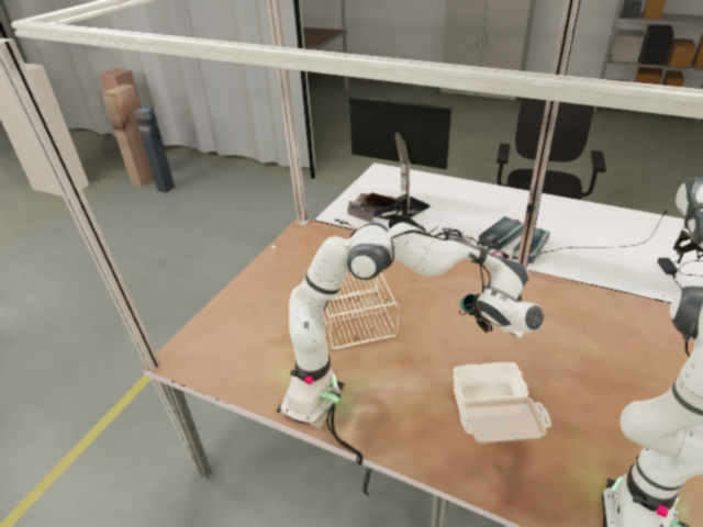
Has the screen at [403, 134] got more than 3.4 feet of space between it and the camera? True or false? true
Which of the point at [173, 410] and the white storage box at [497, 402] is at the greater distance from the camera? the point at [173, 410]
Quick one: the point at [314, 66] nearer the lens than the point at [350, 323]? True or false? true
